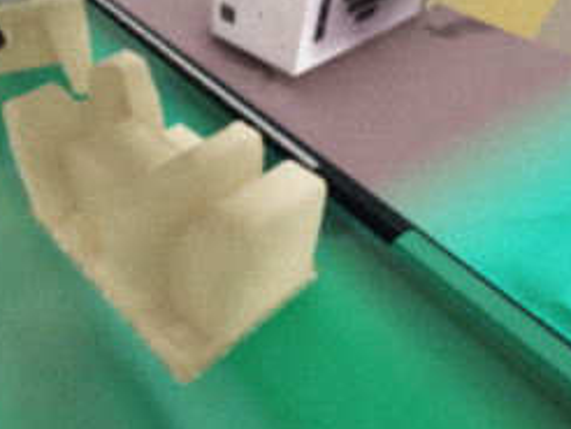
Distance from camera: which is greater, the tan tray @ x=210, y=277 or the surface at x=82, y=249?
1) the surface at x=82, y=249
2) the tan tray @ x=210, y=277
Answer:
1
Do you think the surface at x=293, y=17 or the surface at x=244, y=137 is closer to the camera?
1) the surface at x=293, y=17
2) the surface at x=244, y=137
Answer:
2
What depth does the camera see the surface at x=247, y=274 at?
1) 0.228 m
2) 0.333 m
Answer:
1
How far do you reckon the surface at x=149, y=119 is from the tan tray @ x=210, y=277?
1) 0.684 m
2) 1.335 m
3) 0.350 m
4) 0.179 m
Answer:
4
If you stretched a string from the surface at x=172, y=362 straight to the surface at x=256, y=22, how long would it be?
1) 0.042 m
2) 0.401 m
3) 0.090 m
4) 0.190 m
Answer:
2
